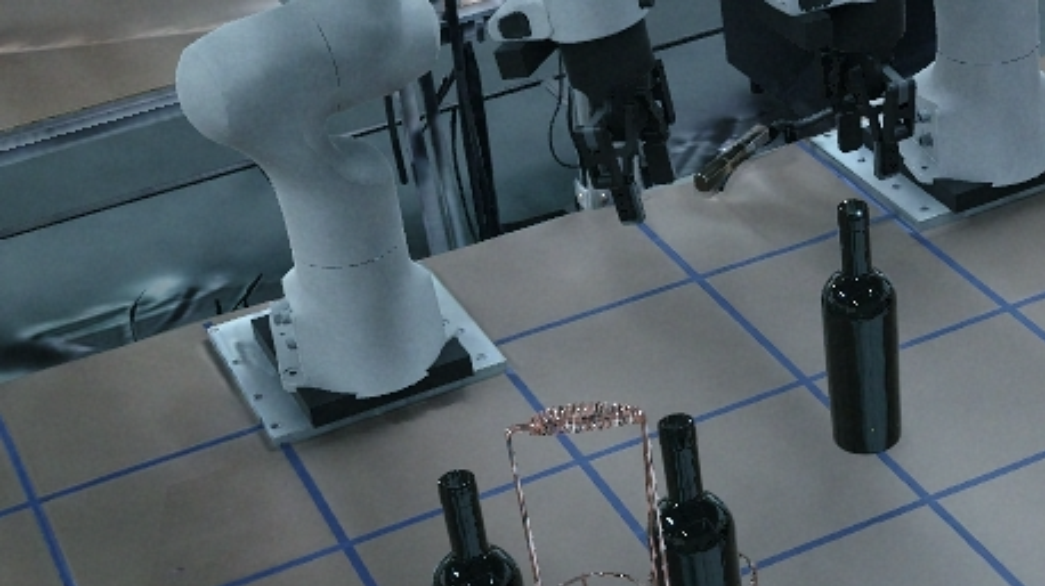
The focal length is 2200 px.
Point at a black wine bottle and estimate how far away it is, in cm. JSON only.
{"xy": [849, 299], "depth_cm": 198.8}
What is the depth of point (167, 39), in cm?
305.9
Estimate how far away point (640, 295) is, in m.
2.36
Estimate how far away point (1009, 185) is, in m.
2.44
